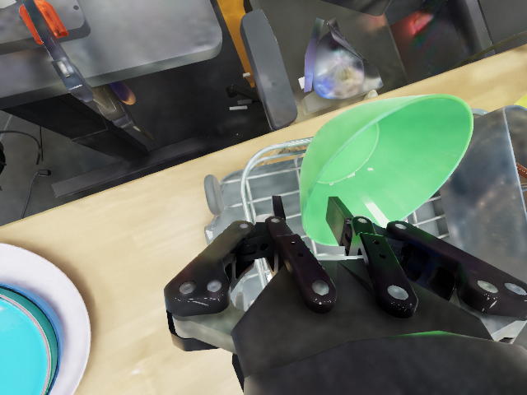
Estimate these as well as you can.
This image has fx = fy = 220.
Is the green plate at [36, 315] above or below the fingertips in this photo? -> below
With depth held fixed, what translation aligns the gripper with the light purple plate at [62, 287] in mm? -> left: 281; down: 134
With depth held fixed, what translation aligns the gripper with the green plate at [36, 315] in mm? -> left: 281; down: 139
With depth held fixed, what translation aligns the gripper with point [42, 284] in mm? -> left: 301; down: 126
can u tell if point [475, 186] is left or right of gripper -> right
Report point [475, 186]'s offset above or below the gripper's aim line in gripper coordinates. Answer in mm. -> down: 23
